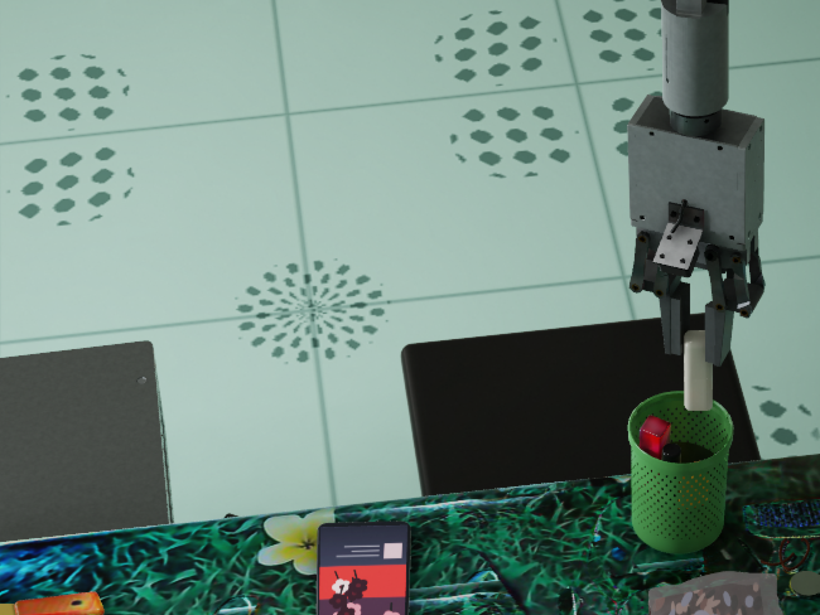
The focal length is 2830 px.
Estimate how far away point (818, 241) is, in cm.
362.4
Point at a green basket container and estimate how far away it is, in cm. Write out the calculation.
Position in the image: (654, 529)
Endpoints: (680, 390), (680, 554)
Apparent size = 554 - 390 = 164 px
Actual size ≈ 13.1 cm
Depth = focal length × actual size / apparent size = 2830 × 13.1 / 164 = 226.1 cm
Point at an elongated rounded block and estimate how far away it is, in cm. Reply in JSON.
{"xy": [698, 400], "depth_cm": 218.7}
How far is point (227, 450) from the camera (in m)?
3.418
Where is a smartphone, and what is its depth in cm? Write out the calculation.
Position in the image: (379, 561)
Endpoints: (316, 603), (408, 604)
Apparent size = √((408 - 316)² + (604 - 603)²) = 92 px
Actual size ≈ 7.3 cm
Depth = focal length × actual size / apparent size = 2830 × 7.3 / 92 = 224.6 cm
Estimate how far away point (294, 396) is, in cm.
347.8
